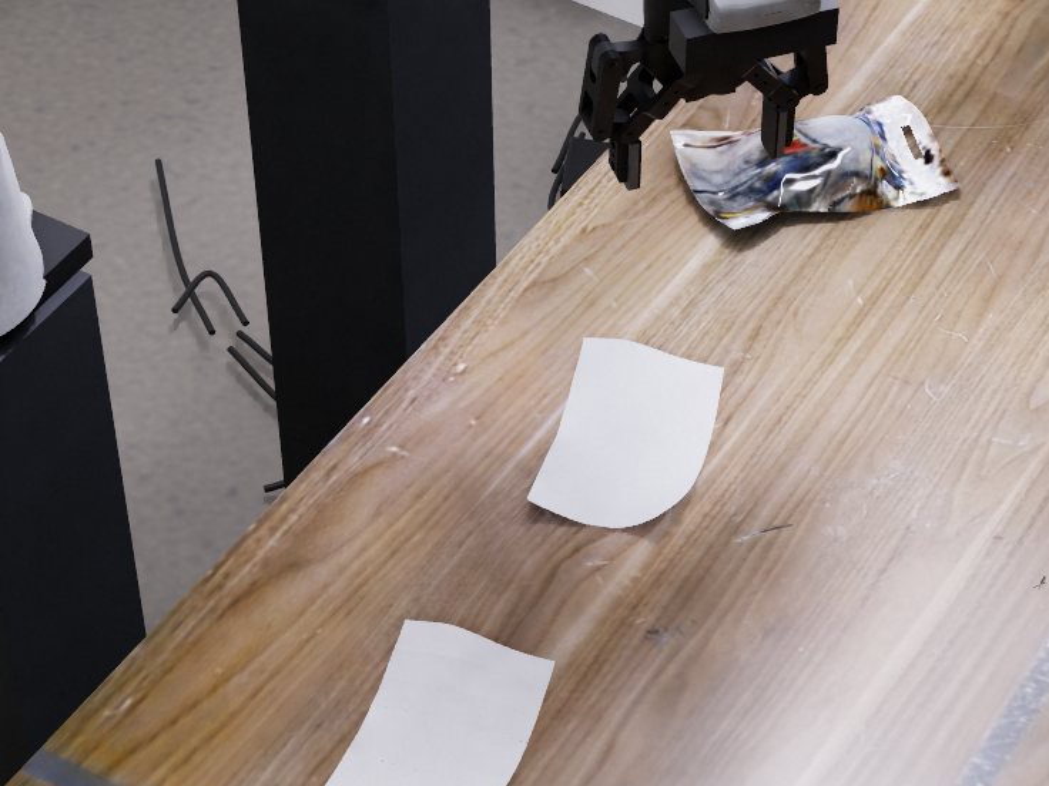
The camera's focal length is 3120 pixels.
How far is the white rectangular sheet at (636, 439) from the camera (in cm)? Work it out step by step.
Physical size: about 9.8 cm
Edge pixels: (563, 413), (702, 463)
Size in the image = sqrt((702 - 563)^2 + (463 - 413)^2) = 148 px
Depth = focal length * physical size / size in the image = 3120 * 9.8 / 148 = 206.6 cm
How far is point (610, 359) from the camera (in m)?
2.026
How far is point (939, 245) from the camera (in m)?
2.133
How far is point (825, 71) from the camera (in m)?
1.833
